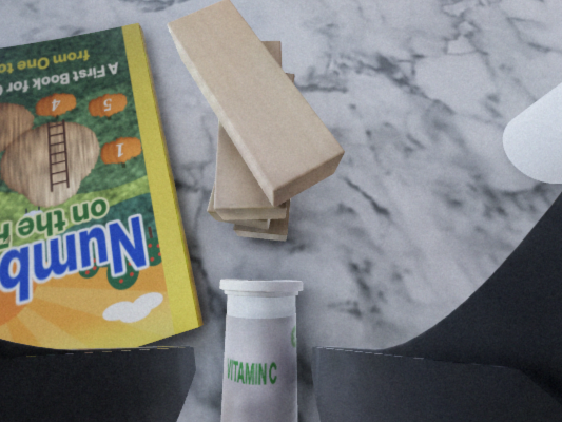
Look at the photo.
Question: how far to strafe and how far to raise or lower to aim at point (264, 74)
Answer: 0.5 centimetres to the right, then 10.3 centimetres up

